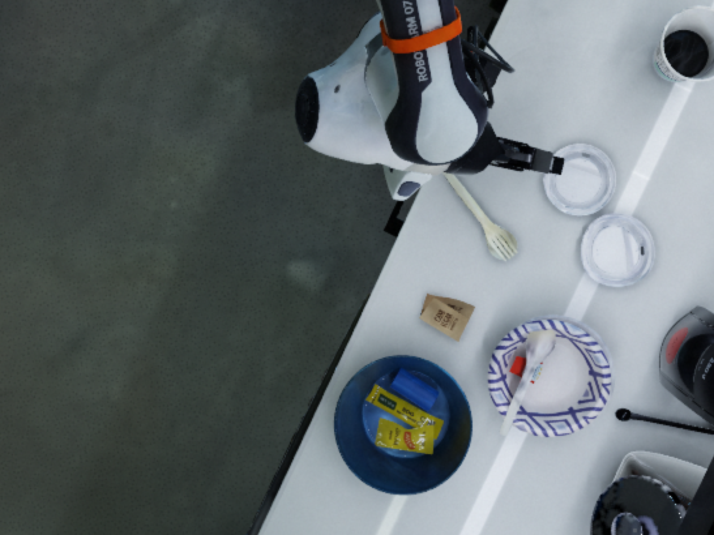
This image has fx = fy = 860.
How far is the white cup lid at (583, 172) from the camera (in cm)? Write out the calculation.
Real span ≈ 9.3 cm
Edges: (565, 212), (595, 147)
Span in the image = √((595 − 565)² + (212 − 147)²) = 72 px
Depth = focal length × real span / span in the image = 860 × 9.3 / 72 = 111.1 cm
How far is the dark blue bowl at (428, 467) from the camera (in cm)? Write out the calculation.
Real span ≈ 17.7 cm
Edges: (403, 355), (403, 495)
Span in the image = 495 − 355 = 140 px
Depth = focal length × real span / span in the image = 860 × 17.7 / 140 = 108.7 cm
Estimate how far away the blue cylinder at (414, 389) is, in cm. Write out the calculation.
Real span ≈ 6.0 cm
Edges: (395, 377), (434, 402)
Span in the image = √((434 − 395)² + (402 − 377)²) = 46 px
Depth = focal length × real span / span in the image = 860 × 6.0 / 46 = 112.2 cm
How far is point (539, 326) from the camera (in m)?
1.075
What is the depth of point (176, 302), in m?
2.053
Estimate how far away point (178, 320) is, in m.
2.053
